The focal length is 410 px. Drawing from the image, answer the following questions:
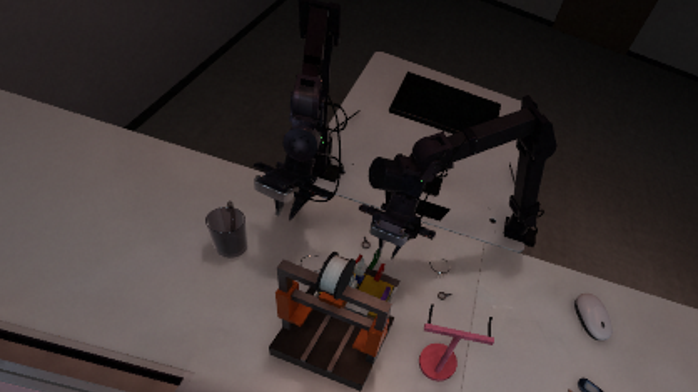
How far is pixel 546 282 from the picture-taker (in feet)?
3.296

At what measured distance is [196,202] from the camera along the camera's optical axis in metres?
1.122

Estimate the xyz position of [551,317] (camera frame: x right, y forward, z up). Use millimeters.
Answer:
(522, 925, -310)

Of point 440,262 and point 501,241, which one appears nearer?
point 440,262

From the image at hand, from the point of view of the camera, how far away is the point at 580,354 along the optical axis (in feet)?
2.798

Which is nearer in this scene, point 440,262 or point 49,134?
point 440,262

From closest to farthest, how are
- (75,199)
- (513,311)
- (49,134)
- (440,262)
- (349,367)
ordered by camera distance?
(349,367) < (513,311) < (440,262) < (75,199) < (49,134)

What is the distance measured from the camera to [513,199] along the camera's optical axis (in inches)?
40.53

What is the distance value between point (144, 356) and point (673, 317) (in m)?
1.281

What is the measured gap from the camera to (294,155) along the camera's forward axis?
0.843m

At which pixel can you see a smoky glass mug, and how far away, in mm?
(232, 246), 975 mm

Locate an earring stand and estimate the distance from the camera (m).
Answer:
[436, 366], 0.802 m

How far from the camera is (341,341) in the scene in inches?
32.72

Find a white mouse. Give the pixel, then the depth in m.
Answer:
[598, 331], 0.872 m

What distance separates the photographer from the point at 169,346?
854 mm

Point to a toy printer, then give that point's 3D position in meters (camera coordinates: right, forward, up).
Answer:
[336, 341], at (-0.015, 0.831, -0.298)

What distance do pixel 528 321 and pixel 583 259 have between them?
1.445 meters

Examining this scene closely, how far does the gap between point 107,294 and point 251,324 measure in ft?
0.895

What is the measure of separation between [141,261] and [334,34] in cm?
64.7

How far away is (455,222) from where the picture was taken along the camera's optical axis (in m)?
1.147

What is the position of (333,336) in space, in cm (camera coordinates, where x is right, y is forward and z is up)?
(-2.2, 83.9, -28.9)
